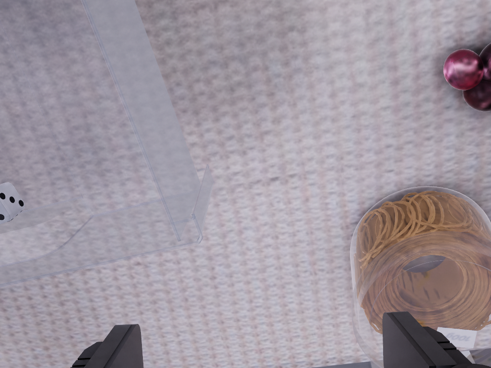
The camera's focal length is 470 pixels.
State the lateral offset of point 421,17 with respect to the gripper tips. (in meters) I'd say 0.085 meters right.
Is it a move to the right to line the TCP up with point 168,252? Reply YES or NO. NO.
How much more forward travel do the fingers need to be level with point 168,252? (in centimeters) 16.5 centimeters ahead.
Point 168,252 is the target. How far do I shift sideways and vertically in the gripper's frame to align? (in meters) The gripper should go 0.059 meters left and 0.011 meters down.
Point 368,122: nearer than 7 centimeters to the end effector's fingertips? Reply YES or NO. NO.
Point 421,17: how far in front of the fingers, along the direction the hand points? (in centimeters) Approximately 10.8 centimeters.
